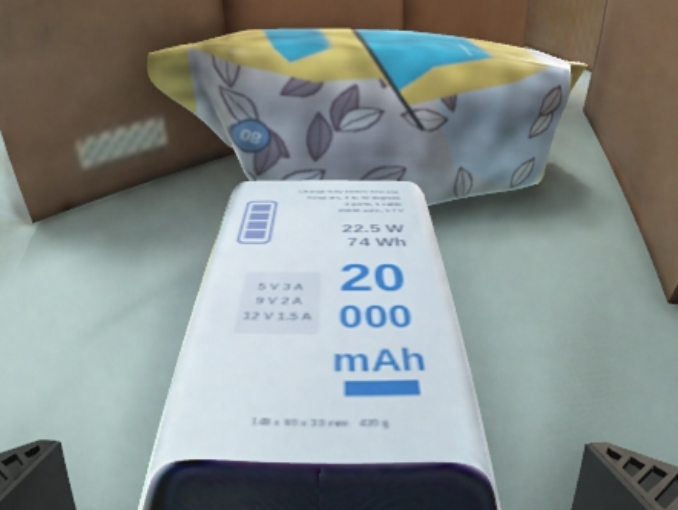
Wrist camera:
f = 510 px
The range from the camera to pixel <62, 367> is 14 centimeters.
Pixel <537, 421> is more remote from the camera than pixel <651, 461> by 6 centimeters.
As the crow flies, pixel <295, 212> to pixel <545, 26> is 43 centimeters.
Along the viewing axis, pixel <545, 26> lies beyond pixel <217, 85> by 26 centimeters.
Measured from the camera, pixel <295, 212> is 16 centimeters away.
